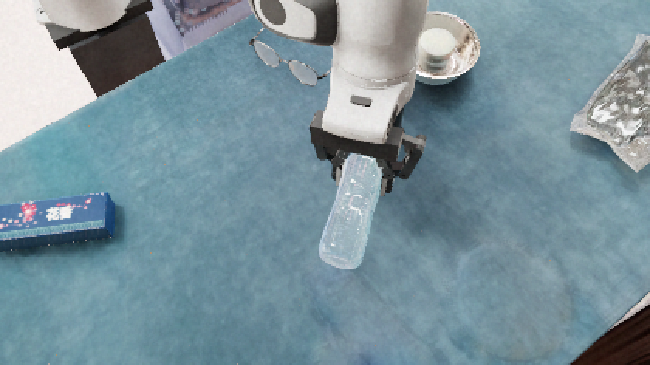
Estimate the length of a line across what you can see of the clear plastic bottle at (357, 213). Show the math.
Physical span ≈ 5.0 cm
Edges: (333, 205), (372, 218)
Span in the image = sqrt((372 - 333)^2 + (218 - 205)^2) = 41 px
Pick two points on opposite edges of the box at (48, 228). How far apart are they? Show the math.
Physical span ≈ 6.2 cm
Edges: (45, 199), (50, 245)
Span in the image = sqrt((50 - 45)^2 + (245 - 199)^2) = 46 px
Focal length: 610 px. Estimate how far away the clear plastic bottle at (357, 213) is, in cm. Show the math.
Depth = focal length * physical span / span in the image = 610 * 5.0 / 41 = 74.4 cm
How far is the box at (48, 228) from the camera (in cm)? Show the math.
Depth = focal length * physical span / span in the image = 610 * 6.2 / 46 = 82.2 cm
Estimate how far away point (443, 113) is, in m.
0.93
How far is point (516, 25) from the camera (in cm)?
101.1
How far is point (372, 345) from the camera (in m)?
0.76
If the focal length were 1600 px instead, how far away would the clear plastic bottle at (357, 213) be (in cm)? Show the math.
Depth = focal length * physical span / span in the image = 1600 * 5.0 / 41 = 195.1 cm
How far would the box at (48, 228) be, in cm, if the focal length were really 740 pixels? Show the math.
Depth = focal length * physical span / span in the image = 740 * 6.2 / 46 = 99.7 cm
